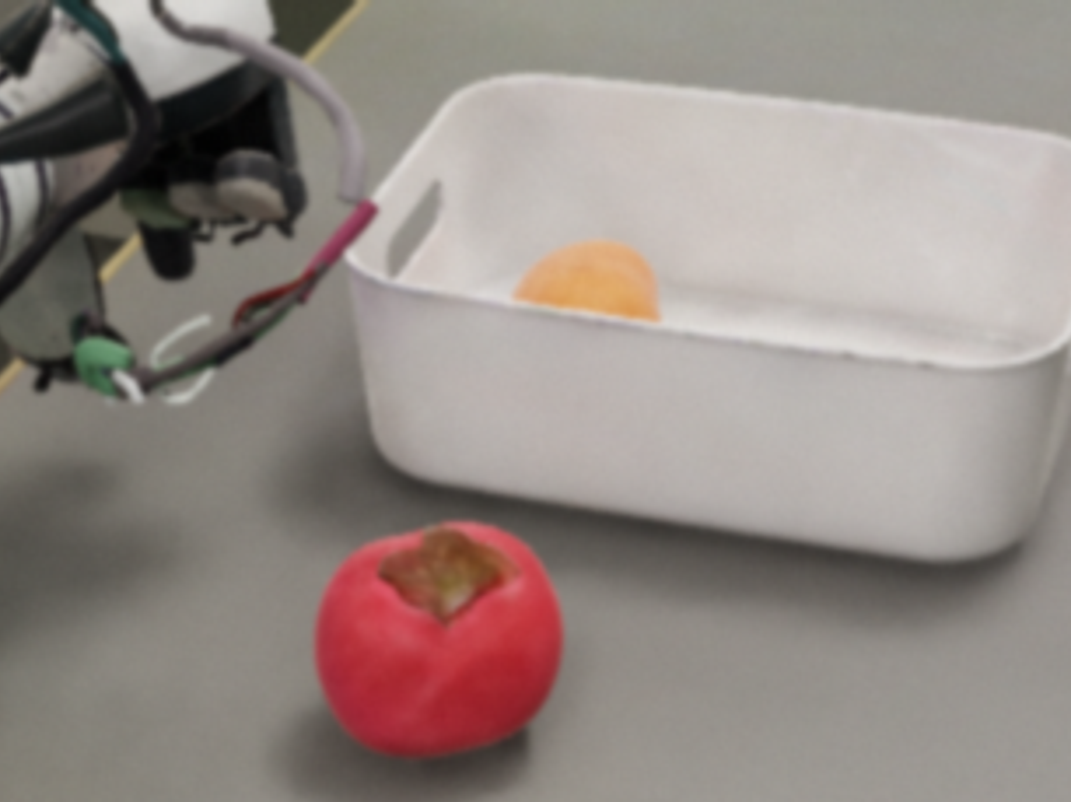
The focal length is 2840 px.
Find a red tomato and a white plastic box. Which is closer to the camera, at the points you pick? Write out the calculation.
Red tomato: at (411, 649), depth ≈ 93.0 cm
White plastic box: at (918, 323), depth ≈ 120.5 cm
Depths: 93.0 < 120.5
Answer: red tomato
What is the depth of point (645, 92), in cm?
119.5
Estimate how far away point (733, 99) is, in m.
1.185
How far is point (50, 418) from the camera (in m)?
1.161
